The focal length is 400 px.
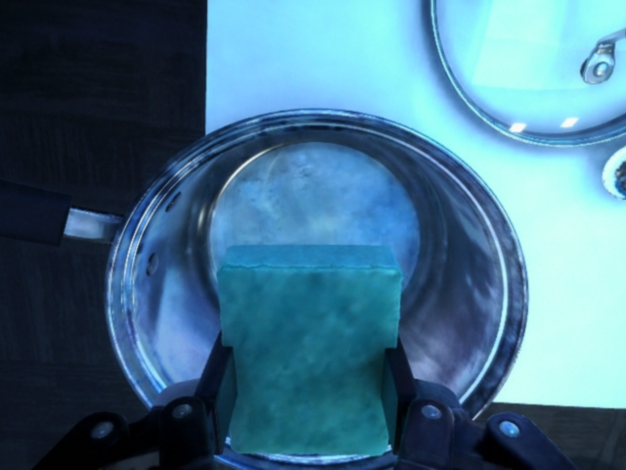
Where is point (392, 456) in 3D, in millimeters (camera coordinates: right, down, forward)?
(39, 109, 199)

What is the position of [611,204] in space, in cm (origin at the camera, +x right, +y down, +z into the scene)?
(18.9, -2.0, 25.7)

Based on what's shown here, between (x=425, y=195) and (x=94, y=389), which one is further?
(x=94, y=389)

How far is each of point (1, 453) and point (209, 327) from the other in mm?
1307

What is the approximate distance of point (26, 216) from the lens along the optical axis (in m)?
0.151

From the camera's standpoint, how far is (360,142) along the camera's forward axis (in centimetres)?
23.6

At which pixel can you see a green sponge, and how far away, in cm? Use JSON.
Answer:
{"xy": [295, 361], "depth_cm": 14.1}

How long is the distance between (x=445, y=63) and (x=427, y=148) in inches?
3.67

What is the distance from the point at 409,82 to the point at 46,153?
0.885 meters

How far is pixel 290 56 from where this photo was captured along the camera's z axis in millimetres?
229

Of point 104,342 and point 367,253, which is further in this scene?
point 104,342

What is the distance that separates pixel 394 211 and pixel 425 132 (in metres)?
0.050

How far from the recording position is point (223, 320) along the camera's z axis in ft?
0.445

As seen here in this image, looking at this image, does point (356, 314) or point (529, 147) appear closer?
point (356, 314)

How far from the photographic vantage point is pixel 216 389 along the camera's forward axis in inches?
4.67

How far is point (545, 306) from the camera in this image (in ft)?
0.922

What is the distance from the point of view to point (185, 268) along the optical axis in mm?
247

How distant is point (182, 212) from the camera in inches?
8.86
